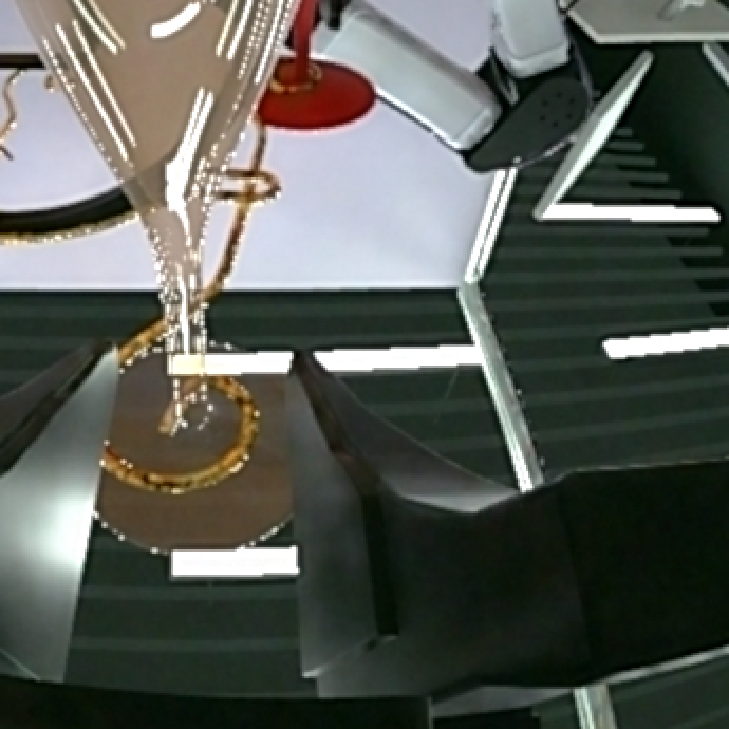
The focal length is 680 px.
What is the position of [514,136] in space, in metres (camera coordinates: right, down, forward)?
(0.133, -0.189, 0.552)

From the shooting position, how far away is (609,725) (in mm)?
742

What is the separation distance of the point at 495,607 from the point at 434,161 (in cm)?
101.0

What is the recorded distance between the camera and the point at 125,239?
101.6cm

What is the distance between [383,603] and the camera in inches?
2.77

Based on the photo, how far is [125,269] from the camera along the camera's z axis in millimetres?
1065

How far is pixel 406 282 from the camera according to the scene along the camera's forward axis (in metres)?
1.194

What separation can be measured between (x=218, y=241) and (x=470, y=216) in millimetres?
414

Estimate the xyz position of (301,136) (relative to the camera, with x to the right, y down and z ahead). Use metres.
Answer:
(-0.086, -0.322, 0.923)

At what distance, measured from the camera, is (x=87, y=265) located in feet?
3.424

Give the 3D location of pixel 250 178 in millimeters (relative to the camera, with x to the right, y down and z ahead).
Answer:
(-43, -70, 248)

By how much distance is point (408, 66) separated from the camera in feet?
1.656

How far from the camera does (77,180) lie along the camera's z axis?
911mm

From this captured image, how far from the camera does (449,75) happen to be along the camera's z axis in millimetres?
519

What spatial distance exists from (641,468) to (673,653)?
1.1 centimetres
